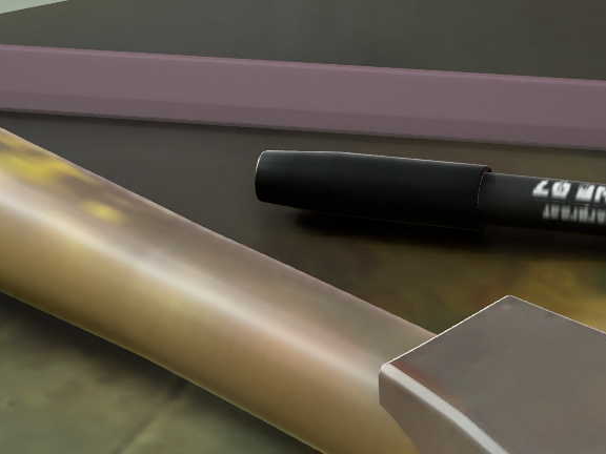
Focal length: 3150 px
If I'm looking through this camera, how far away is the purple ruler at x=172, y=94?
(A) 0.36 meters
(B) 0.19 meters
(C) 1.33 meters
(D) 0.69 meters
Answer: (D)
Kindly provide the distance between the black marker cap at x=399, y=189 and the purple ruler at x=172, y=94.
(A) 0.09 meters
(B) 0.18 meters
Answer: (A)
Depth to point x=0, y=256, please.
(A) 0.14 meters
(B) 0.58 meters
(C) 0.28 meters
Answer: (B)
